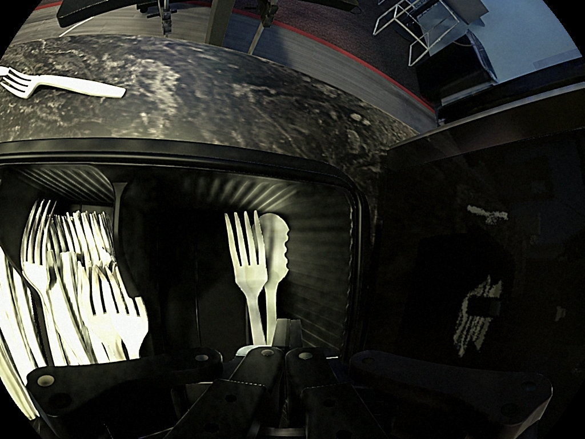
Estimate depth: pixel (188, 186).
About 11 centimetres from the camera.
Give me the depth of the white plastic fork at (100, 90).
It's 12 centimetres away.
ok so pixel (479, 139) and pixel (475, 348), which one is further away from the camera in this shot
I'd go with pixel (479, 139).
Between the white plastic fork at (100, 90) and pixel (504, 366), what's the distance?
approx 35 centimetres
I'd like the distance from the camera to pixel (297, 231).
16 centimetres, roughly.
